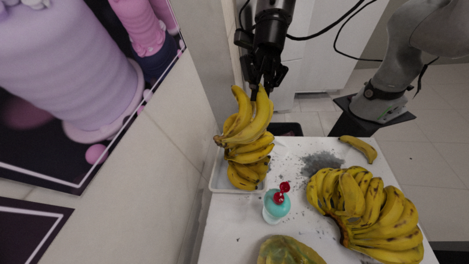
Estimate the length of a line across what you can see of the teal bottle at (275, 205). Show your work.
Real span ≈ 6.1 cm
Edges: (263, 205), (290, 207)
Span in the image = sqrt((290 - 263)^2 + (207 - 205)^2) = 27 px
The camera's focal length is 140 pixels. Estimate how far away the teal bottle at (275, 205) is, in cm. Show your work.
Distance = focal length * real span / span in the image = 140 * 6.1 / 27 = 31.6 cm
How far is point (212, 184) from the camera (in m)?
0.547
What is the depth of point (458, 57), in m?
0.379
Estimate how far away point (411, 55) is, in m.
0.481
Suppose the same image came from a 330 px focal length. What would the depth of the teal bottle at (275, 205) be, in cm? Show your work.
Distance = focal length * real span / span in the image = 330 * 6.1 / 27 = 74.6 cm
